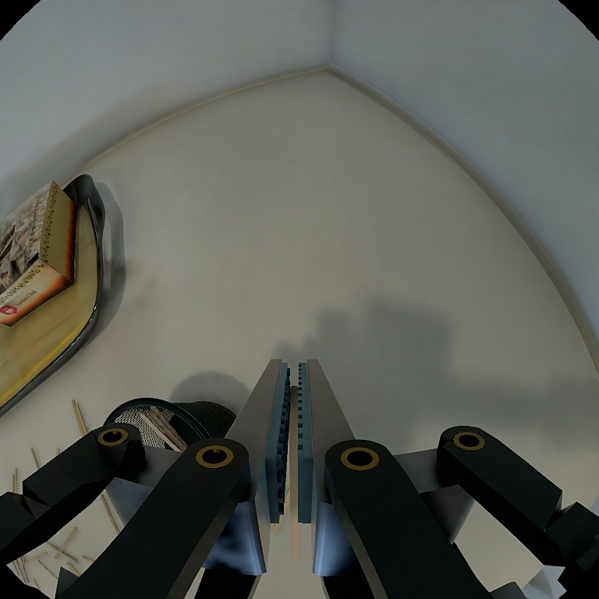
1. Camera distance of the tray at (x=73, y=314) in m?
0.254 m.
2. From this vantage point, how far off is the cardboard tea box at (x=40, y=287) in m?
0.228 m.
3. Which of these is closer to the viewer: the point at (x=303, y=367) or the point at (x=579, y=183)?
The point at (x=303, y=367).
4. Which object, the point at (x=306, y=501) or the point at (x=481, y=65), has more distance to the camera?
The point at (x=481, y=65).
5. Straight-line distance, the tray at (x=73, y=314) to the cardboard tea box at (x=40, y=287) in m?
0.060 m.
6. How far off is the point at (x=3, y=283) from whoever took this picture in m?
0.213 m.
